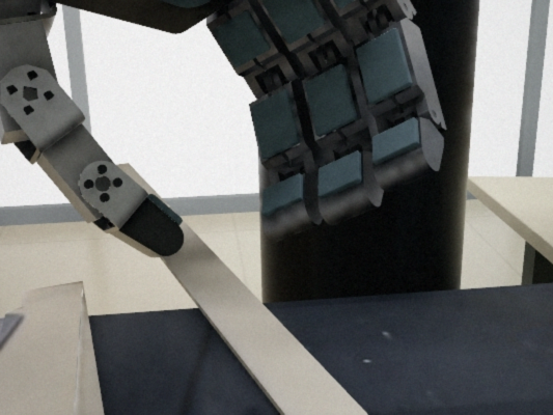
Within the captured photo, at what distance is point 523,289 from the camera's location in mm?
337

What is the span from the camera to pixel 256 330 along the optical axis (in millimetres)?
302

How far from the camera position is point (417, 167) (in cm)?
32.5

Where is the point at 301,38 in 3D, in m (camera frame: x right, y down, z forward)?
(0.012, -0.083, 0.383)

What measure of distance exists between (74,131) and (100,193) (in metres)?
0.028

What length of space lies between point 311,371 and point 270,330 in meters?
0.034

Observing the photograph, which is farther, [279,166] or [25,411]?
[279,166]

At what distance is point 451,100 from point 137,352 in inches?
11.96

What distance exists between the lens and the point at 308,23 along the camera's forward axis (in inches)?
14.77

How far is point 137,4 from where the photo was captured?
0.336 m

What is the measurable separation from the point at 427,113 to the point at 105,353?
171 millimetres

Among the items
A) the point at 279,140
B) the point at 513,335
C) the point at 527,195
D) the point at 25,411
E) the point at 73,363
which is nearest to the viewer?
the point at 25,411

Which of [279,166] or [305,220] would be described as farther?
[279,166]

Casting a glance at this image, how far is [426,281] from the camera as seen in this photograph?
0.548m

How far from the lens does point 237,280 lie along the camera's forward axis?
0.344 metres

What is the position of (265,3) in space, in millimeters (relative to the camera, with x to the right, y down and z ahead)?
(-6, -99, 376)

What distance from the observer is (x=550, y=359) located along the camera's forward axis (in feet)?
0.929

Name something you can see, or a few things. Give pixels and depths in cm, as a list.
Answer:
- long cream strip [49,367]: 27.4 cm
